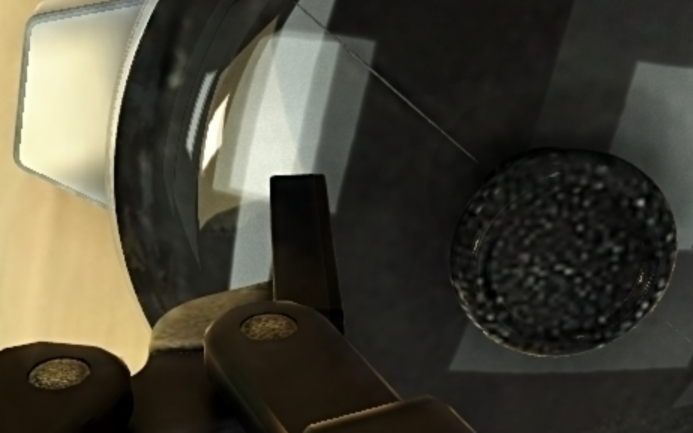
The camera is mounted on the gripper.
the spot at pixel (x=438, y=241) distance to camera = 19.3 cm
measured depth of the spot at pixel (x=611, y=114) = 18.7 cm
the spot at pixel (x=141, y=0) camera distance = 20.2 cm
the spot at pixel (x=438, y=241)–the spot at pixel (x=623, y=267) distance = 2.7 cm
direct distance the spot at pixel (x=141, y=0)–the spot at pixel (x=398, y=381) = 6.8 cm
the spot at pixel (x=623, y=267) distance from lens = 18.1 cm
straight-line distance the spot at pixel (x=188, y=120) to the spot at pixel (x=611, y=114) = 5.8 cm
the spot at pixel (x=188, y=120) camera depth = 18.5 cm
